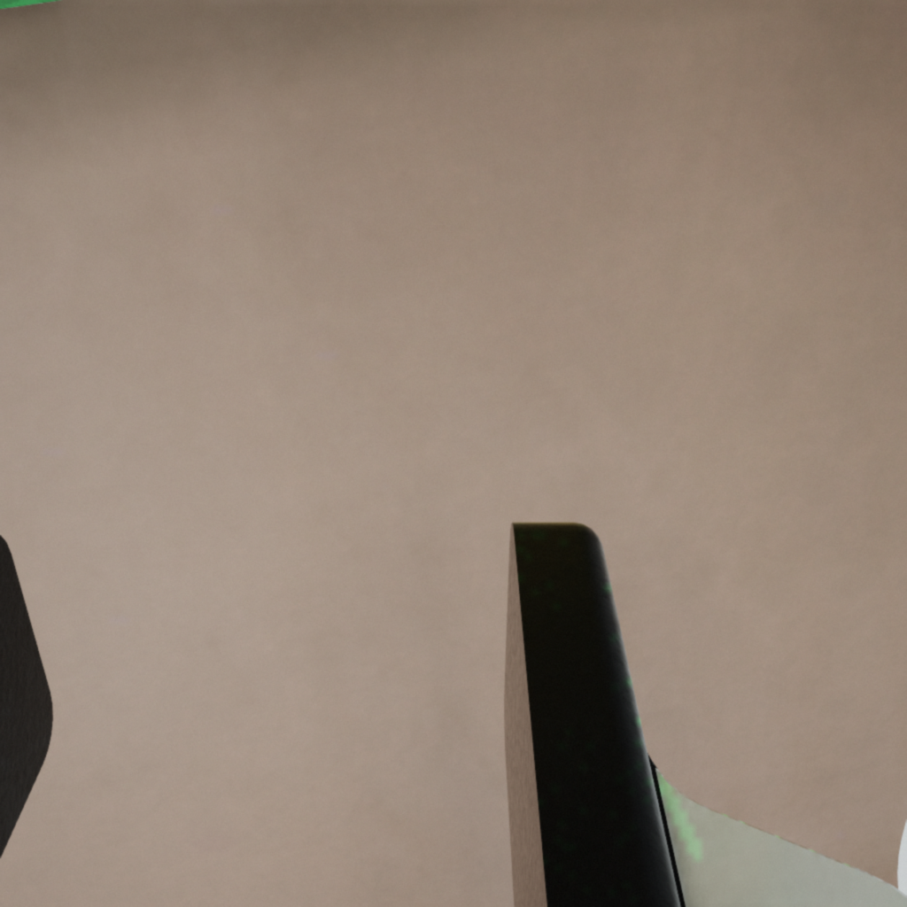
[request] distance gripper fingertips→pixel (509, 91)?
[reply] 22.4 cm
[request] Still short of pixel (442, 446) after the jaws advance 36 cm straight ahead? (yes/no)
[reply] no
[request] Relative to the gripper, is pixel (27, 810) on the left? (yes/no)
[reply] yes
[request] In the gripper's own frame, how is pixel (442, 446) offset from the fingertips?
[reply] 1.1 cm to the right, 11.2 cm down, 21.5 cm forward
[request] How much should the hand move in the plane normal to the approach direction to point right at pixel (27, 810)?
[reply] 13.6 cm to the left, 23.7 cm down
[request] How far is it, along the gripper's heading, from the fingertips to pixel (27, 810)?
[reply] 17.6 cm
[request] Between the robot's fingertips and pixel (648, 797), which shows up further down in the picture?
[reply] pixel (648, 797)
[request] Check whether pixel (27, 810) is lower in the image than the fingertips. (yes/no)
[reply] yes
